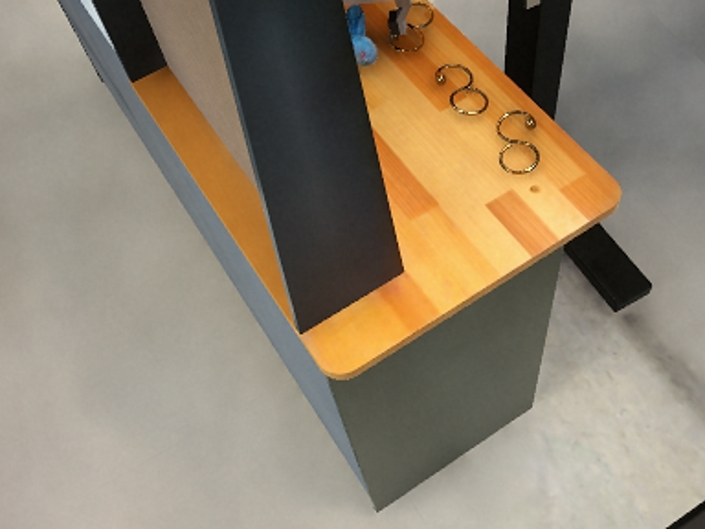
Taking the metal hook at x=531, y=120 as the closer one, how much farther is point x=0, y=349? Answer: Approximately 63.7cm.
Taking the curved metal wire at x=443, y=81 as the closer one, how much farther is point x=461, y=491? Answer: Approximately 38.4cm.
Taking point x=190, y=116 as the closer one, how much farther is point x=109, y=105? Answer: Approximately 83.4cm.
